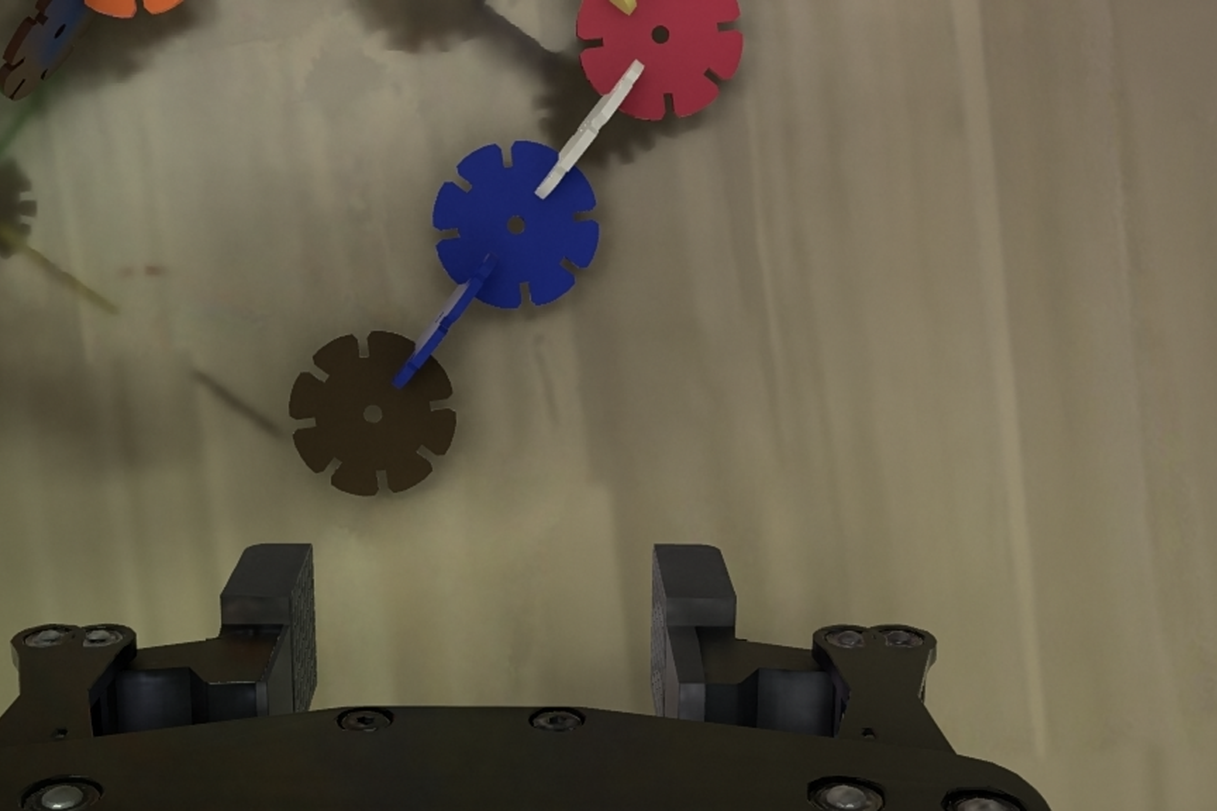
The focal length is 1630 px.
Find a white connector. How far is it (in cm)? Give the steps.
Location: (548, 183)
Opposite edges: (539, 195), (639, 62)
Size in pixels = sqrt((639 - 539)^2 + (195 - 62)^2) = 166 px
True size ≈ 3.1 cm
Distance from the camera = focal length * true size / size in pixels = 1630 * 3.1 / 166 = 30.4 cm
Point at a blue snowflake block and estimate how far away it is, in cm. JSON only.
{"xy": [507, 192], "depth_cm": 31.5}
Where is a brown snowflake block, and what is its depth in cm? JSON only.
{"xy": [327, 400], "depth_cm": 31.6}
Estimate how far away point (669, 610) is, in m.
0.175
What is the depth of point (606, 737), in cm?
13.5
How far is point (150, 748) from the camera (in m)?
0.133
